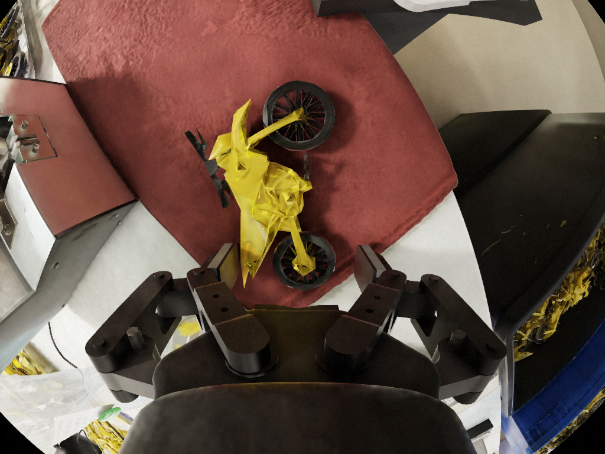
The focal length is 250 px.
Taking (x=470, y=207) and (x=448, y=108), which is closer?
(x=470, y=207)

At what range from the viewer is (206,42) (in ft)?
0.379

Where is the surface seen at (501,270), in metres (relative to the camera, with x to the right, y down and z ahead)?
(0.265, 0.058, 0.258)

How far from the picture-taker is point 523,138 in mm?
419

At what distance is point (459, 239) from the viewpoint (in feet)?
0.547

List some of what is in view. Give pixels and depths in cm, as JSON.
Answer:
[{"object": "yellow toy motorcycle", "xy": [246, 172], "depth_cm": 12.2}]

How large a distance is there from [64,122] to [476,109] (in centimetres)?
122.1

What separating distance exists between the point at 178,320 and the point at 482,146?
714 mm

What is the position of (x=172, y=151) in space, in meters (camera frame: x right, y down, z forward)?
(-0.080, -0.047, 0.136)

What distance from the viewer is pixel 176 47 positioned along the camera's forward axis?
114mm

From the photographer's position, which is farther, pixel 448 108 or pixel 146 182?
pixel 448 108

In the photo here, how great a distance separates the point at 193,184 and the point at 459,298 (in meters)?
0.154

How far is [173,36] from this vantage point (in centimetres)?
11.2

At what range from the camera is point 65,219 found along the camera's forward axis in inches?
3.19

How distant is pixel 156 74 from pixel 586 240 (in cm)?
44.7

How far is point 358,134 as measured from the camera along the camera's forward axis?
0.455 ft

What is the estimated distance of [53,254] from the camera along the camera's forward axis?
0.255ft

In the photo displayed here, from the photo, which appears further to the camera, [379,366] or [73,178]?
[73,178]
